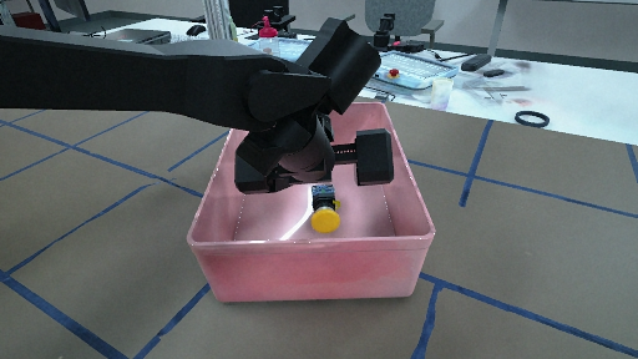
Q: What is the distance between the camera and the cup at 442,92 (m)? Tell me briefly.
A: Relative to the camera, the cup at 442,92 sits at a depth of 0.960 m.
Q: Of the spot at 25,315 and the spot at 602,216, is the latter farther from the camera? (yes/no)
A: Yes
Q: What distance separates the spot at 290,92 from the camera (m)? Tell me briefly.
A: The spot at 290,92 has a depth from the camera of 0.262 m.
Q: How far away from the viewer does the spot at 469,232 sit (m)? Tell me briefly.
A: Looking through the camera, the spot at 469,232 is about 0.485 m away.
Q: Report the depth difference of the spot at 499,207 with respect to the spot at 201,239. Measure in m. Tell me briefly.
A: The depth of the spot at 499,207 exceeds that of the spot at 201,239 by 0.155 m.
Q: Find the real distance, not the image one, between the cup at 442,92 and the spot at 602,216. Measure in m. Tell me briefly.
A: The Euclidean distance from the cup at 442,92 to the spot at 602,216 measures 0.541 m.
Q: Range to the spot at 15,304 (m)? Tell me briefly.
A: The depth of the spot at 15,304 is 0.410 m.
